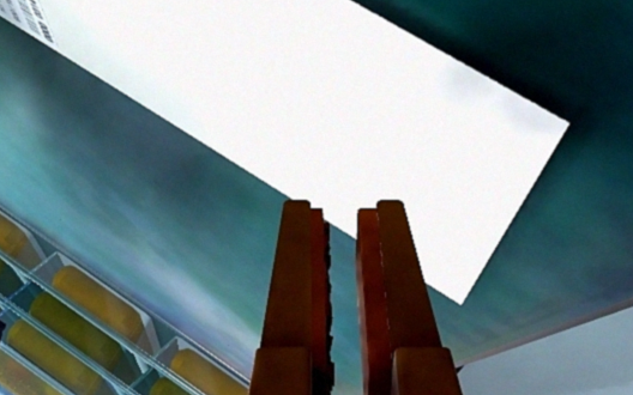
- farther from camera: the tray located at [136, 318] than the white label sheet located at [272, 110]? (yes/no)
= yes
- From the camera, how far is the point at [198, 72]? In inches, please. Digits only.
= 8
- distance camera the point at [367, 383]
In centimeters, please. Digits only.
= 12
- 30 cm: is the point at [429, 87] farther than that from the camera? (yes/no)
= no
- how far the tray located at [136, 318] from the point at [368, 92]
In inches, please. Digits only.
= 16
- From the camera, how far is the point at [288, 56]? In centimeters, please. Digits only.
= 18
